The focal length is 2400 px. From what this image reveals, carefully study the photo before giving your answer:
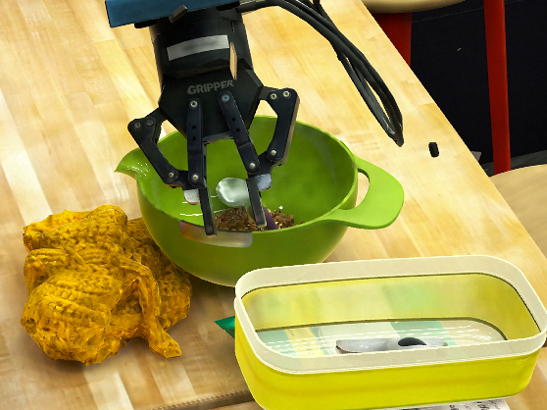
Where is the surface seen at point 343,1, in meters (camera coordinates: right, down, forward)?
(0.072, -0.209, 2.471)

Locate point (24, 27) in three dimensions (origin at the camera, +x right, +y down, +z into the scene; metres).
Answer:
(-0.253, -0.179, 2.435)

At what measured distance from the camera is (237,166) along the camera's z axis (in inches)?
83.77

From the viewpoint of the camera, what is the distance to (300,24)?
2433 mm

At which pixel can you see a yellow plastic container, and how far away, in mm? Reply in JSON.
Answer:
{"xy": [319, 301], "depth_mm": 1874}

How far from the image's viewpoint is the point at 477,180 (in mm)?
2184

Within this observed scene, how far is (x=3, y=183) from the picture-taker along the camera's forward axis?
2.192m

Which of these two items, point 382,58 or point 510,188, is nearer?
point 382,58

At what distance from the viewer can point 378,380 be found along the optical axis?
1791 millimetres

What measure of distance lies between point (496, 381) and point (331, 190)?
325mm

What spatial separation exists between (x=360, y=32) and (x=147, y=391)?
24.07 inches

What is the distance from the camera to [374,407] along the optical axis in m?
1.810

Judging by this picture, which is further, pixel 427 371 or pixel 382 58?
pixel 382 58

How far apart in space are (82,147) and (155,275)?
0.910 feet

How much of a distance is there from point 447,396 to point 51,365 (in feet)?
1.126

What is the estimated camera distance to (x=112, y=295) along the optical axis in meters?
1.945

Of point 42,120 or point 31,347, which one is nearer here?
point 31,347

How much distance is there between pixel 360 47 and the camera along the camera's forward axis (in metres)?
2.391
